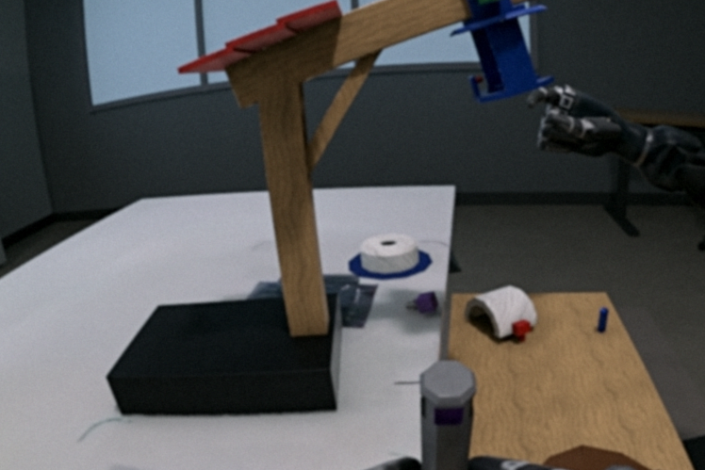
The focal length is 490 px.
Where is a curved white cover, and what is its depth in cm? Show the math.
Pixel: (509, 311)
Edge pixels: (477, 296), (532, 325)
Size in the image = √((532 − 477)² + (325 − 296)²) = 62 px
True size ≈ 8.1 cm
Depth = focal length × true size ÷ size in the image = 490 × 8.1 ÷ 62 = 64.0 cm
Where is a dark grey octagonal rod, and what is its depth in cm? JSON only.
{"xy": [456, 406], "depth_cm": 14.8}
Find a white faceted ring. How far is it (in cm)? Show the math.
Pixel: (376, 255)
Edge pixels: (347, 261), (426, 253)
Size in the image = √((426 − 347)² + (261 − 253)²) = 79 px
True size ≈ 10.5 cm
Depth = focal length × true size ÷ size in the image = 490 × 10.5 ÷ 79 = 65.1 cm
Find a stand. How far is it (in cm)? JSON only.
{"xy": [204, 348], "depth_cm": 37.7}
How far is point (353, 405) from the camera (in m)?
0.373
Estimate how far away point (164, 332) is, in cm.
40.1
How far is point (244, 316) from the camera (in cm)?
42.8
